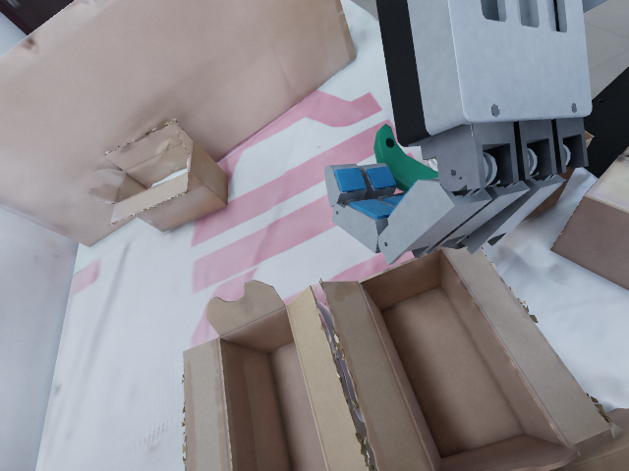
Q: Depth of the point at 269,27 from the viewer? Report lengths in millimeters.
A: About 690 mm.
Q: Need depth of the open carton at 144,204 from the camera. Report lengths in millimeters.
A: About 639 mm.
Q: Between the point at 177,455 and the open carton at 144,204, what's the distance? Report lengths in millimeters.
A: About 484 mm.
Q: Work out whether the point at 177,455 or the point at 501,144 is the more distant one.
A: The point at 177,455.
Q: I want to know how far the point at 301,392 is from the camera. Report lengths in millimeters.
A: About 466 mm.
